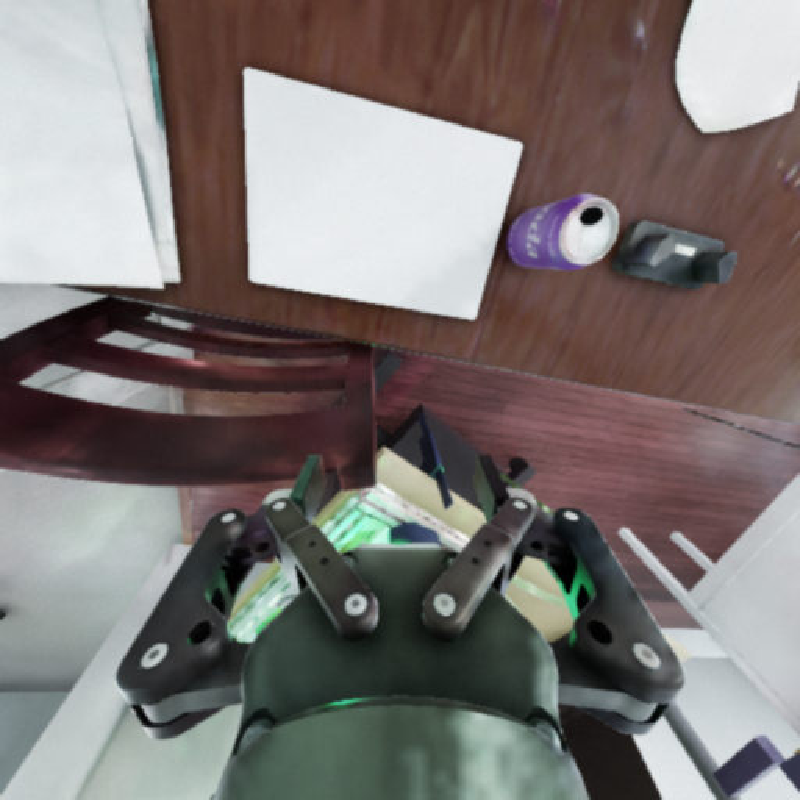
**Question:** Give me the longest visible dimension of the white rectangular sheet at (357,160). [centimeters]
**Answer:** It measures roughly 29.8 centimeters.

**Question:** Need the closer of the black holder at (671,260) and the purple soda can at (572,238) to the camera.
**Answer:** The purple soda can is nearer the lens.

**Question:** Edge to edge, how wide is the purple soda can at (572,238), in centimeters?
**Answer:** roughly 6.8 centimeters

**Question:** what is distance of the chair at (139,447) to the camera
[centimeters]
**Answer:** Depth: 29.6 centimeters.

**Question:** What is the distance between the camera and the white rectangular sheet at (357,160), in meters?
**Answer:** Close to 0.334 meters.

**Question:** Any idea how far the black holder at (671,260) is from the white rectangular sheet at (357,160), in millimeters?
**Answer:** That's roughly 423 millimeters.

